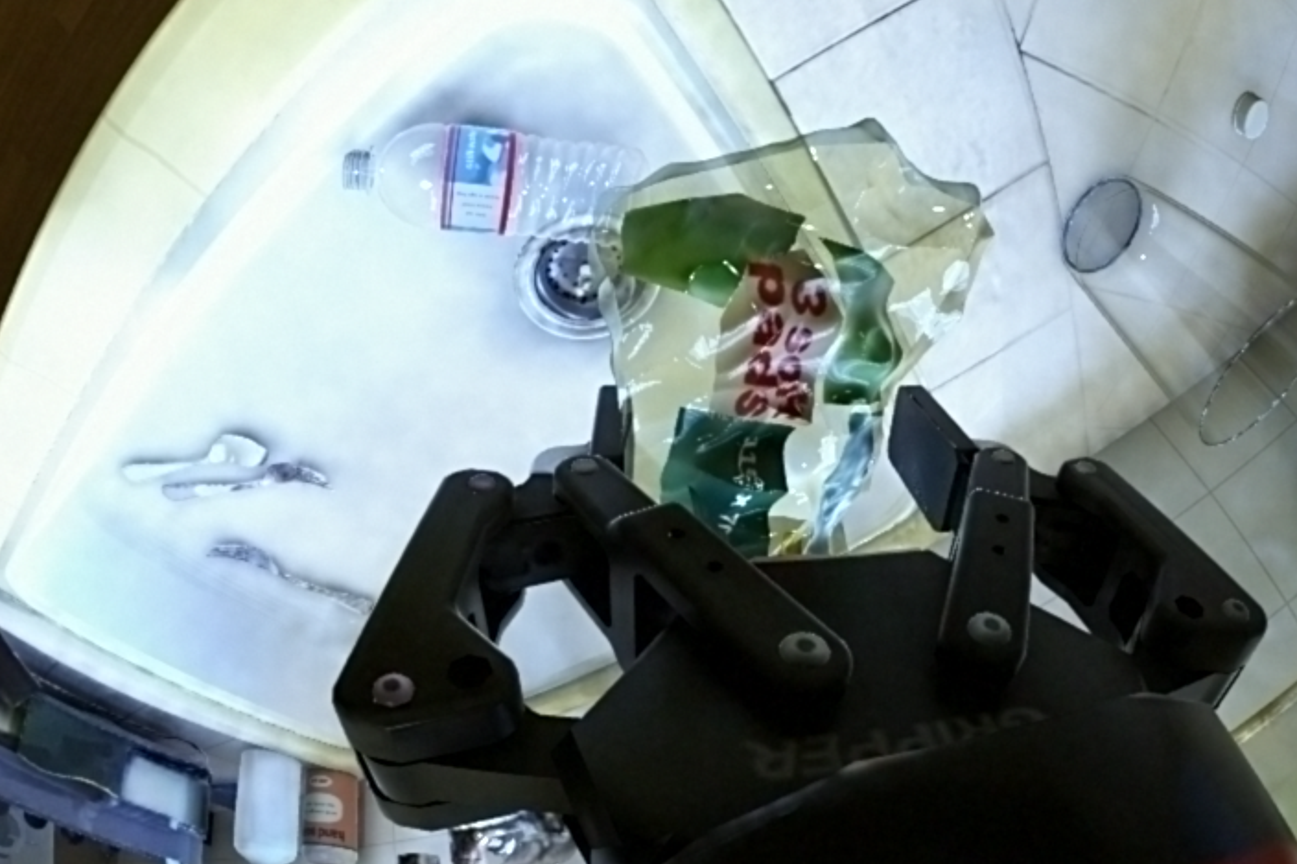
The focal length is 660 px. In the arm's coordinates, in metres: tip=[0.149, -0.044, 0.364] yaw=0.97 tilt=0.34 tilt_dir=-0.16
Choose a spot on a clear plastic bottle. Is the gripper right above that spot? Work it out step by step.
Clear plastic bottle: at (494, 164)
Spot straight below the gripper: (618, 92)
Error right in the picture ~ -0.078 m
Error up in the picture ~ -0.023 m
Picture right, in the arm's axes = (cos(yaw), sin(yaw)) = (cos(0.97), sin(0.97)) = (0.565, 0.825)
Picture up, in the arm's axes = (-sin(yaw), cos(yaw)) = (-0.825, 0.565)
Move = error right * picture right + error up * picture up = -0.078 * (0.565, 0.825) + (-0.023) * (-0.825, 0.565) = (-0.025, -0.077) m
New position = tip + move = (0.149, -0.044) + (-0.025, -0.077) = (0.124, -0.121) m
Distance to move = sqrt((-0.025)**2 + (-0.077)**2) = 0.081 m
Lined up (within 0.02 m)? 0.081 >= 0.02, so no
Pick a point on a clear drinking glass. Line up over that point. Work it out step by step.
Clear drinking glass: at (1213, 323)
Spot straight below the gripper: (618, 92)
Error right in the picture ~ 0.202 m
Error up in the picture ~ 0.008 m, ignoring height (the point only appears below the landing spot because of the viewpoint)
Picture right, in the arm's axes = (cos(yaw), sin(yaw)) = (cos(0.97), sin(0.97)) = (0.565, 0.825)
Picture up, in the arm's axes = (-sin(yaw), cos(yaw)) = (-0.825, 0.565)
Move = error right * picture right + error up * picture up = 0.202 * (0.565, 0.825) + 0.008 * (-0.825, 0.565) = (0.108, 0.171) m
New position = tip + move = (0.149, -0.044) + (0.108, 0.171) = (0.257, 0.127) m
Distance to move = sqrt(0.108**2 + 0.171**2) = 0.202 m
Lined up already (within 0.02 m)? 0.202 >= 0.02, so no
